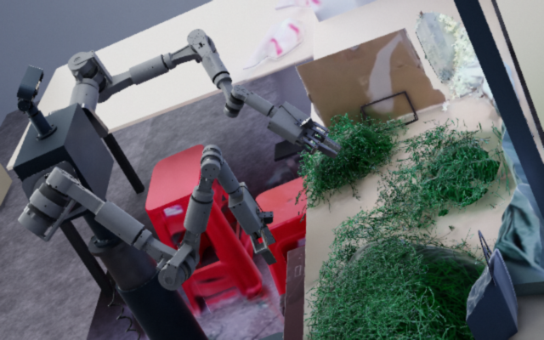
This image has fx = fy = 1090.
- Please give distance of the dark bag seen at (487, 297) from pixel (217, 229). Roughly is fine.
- 2.2 m.
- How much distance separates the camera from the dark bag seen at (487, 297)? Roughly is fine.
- 2.3 m.
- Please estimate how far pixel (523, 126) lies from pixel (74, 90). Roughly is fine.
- 1.5 m.
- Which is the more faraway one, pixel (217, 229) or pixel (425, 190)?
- Pixel (217, 229).
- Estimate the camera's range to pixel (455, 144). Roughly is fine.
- 3.0 m.
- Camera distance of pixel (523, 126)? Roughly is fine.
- 2.4 m.
